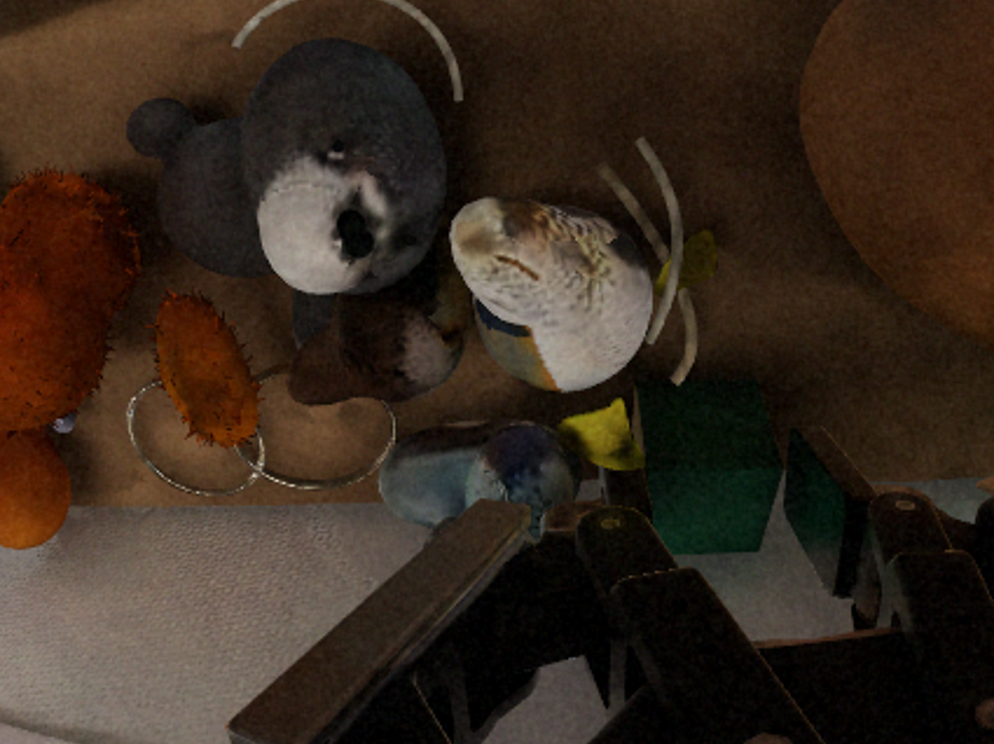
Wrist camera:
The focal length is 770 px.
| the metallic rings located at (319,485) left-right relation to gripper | Left |
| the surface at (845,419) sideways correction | Right: 37 mm |
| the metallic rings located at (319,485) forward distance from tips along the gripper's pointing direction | 21 mm |
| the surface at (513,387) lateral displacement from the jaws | Left: 44 mm |
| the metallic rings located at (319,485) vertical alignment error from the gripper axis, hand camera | Down: 16 mm |
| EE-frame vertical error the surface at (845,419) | Up: 3 mm |
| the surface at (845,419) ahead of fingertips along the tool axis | 17 mm |
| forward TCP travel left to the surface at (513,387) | 15 mm |
